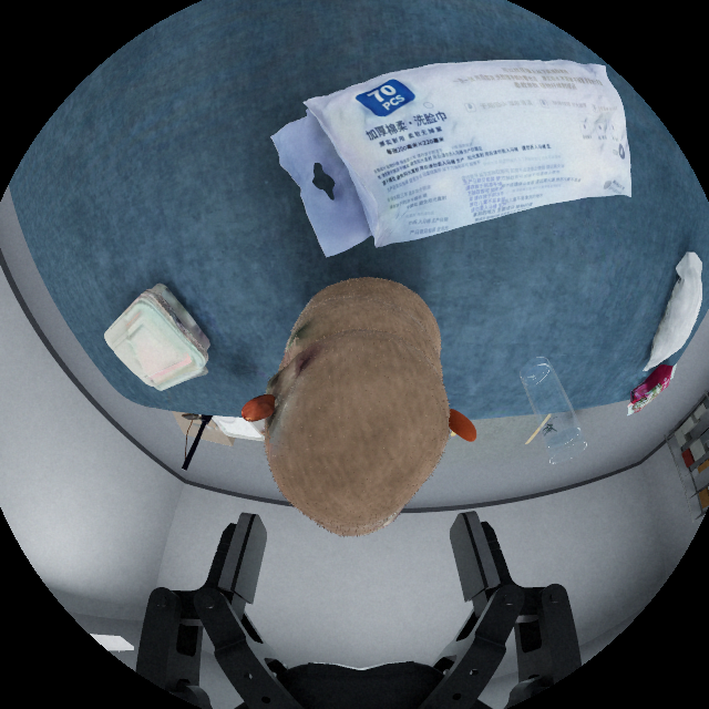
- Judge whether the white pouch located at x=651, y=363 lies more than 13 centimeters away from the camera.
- Yes
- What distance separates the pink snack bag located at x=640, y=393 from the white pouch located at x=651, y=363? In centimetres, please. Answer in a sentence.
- The estimated distance from the white pouch located at x=651, y=363 to the pink snack bag located at x=640, y=393 is 10.0 centimeters.
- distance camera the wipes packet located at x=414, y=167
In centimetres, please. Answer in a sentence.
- Seen from the camera, the wipes packet located at x=414, y=167 lies at a depth of 11.0 centimeters.
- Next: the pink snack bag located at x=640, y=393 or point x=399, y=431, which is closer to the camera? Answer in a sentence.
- Between the pink snack bag located at x=640, y=393 and point x=399, y=431, the one more in the foreground is point x=399, y=431.
